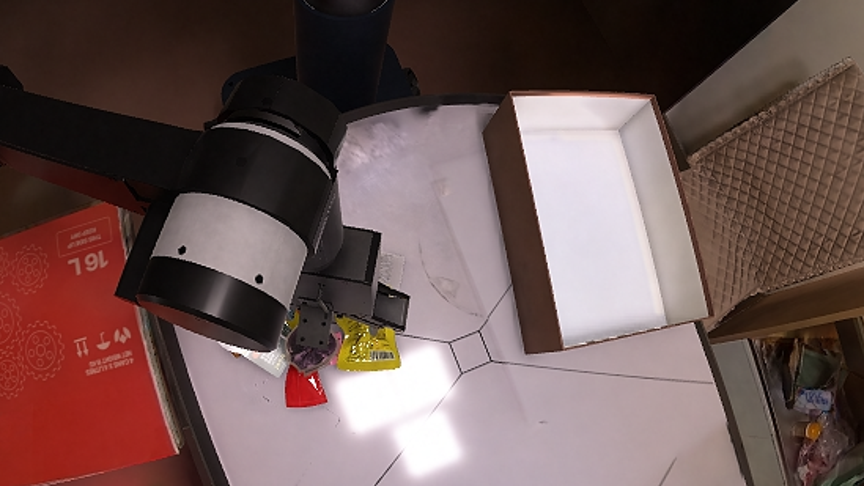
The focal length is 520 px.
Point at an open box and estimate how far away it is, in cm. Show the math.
Pixel: (617, 178)
Edge pixels: (571, 91), (620, 337)
Apparent size = √((620 - 571)² + (337 - 91)²) = 251 px
Actual size ≈ 36.8 cm
Depth = focal length × actual size / apparent size = 520 × 36.8 / 251 = 76.2 cm
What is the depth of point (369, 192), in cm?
70.9
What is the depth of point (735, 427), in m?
0.746
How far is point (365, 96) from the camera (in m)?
0.900
